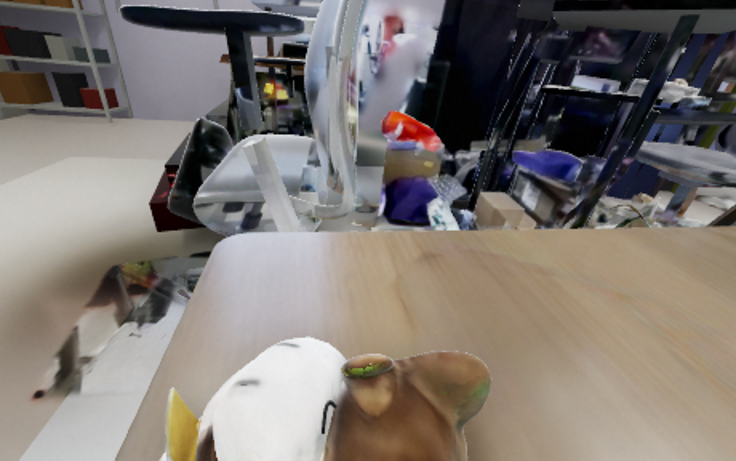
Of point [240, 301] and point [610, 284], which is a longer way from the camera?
point [610, 284]

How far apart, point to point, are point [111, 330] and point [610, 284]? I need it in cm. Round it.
125 centimetres

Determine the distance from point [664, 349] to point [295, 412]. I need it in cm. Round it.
15 centimetres

